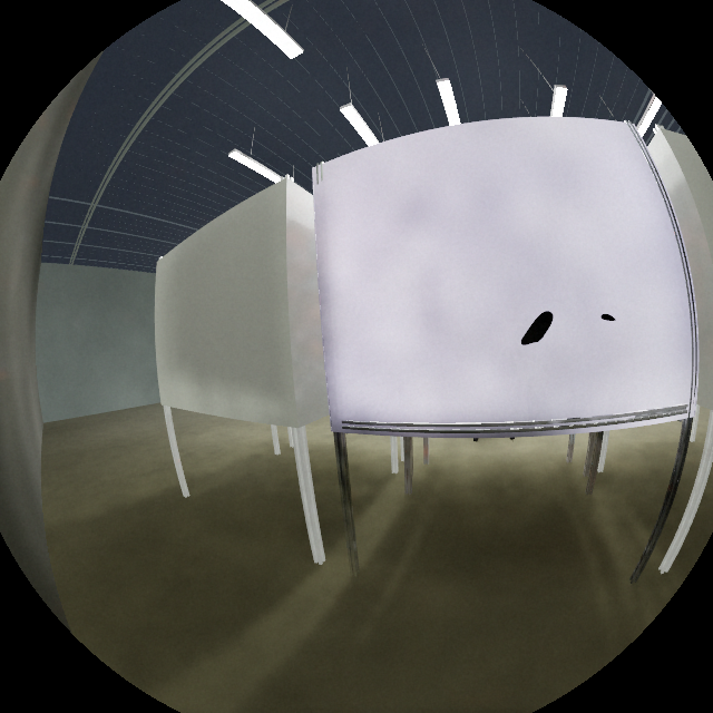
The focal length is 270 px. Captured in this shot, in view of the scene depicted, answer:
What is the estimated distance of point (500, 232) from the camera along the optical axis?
62.4 centimetres

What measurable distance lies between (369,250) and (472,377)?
0.483 meters

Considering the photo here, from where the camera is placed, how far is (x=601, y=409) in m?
0.523

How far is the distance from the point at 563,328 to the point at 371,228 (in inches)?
24.78

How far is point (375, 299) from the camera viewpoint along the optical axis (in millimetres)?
800

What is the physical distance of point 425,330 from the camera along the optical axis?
74.1 cm

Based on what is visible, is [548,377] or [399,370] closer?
[548,377]

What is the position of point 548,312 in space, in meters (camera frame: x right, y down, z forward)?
(0.500, -0.115, 0.585)

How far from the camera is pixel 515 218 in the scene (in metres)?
0.601

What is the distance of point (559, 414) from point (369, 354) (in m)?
0.582

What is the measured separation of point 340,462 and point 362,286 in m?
0.593

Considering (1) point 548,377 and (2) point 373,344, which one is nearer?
(1) point 548,377

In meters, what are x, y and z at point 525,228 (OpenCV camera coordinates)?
(0.460, -0.348, 0.592)

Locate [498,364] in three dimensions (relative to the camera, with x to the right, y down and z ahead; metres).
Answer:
(0.375, 0.022, 0.656)

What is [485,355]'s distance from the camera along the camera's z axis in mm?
671

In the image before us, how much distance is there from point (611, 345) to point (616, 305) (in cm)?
11.0

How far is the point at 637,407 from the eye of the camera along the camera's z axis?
18.23 inches

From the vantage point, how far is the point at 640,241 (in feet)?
1.388

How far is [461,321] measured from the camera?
0.694 m

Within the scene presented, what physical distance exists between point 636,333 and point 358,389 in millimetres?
861
